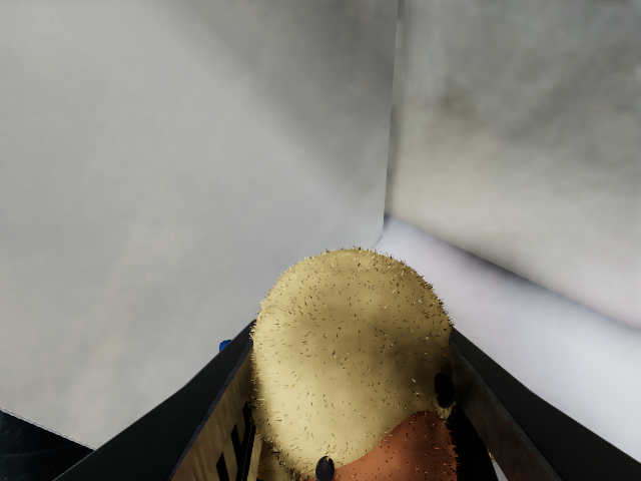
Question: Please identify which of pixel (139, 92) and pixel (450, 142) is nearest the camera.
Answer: Pixel (139, 92).

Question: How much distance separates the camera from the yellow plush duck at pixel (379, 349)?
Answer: 0.067 meters.

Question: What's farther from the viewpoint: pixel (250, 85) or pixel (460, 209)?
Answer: Pixel (460, 209).

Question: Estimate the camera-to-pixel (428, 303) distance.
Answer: 0.081 meters.

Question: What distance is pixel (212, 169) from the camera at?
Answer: 0.112 meters.

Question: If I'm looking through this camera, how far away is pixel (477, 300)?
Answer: 0.229 meters.

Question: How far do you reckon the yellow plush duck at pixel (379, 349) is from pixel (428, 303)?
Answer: 0.019 meters.

